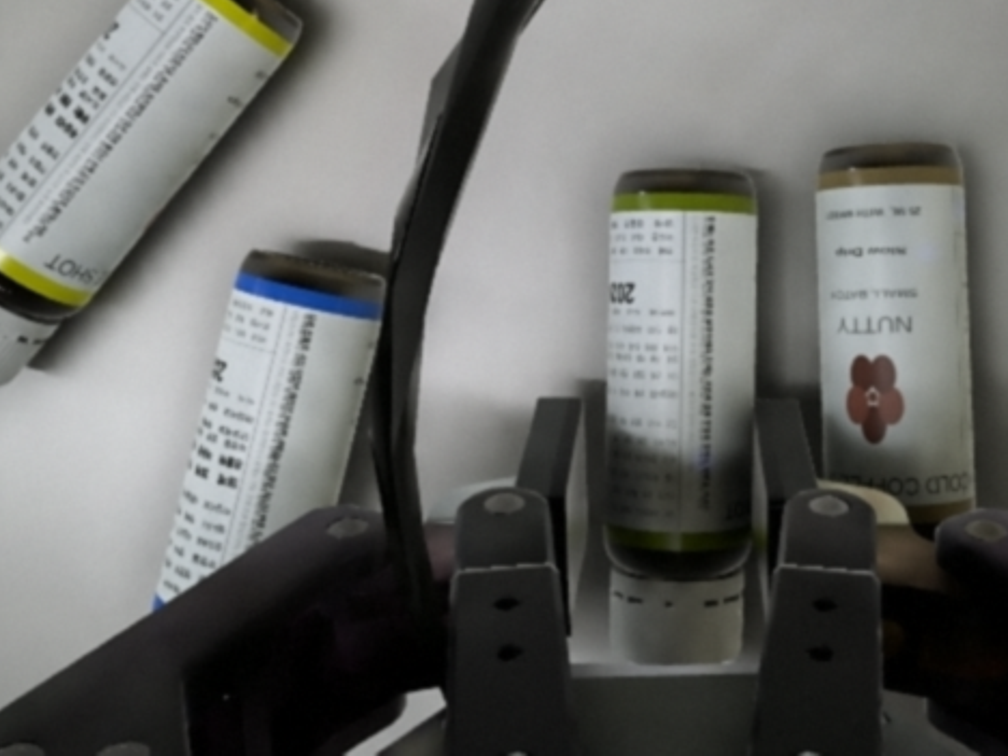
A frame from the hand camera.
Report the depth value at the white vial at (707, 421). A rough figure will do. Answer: 19 cm
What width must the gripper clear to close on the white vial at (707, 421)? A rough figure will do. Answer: 2 cm
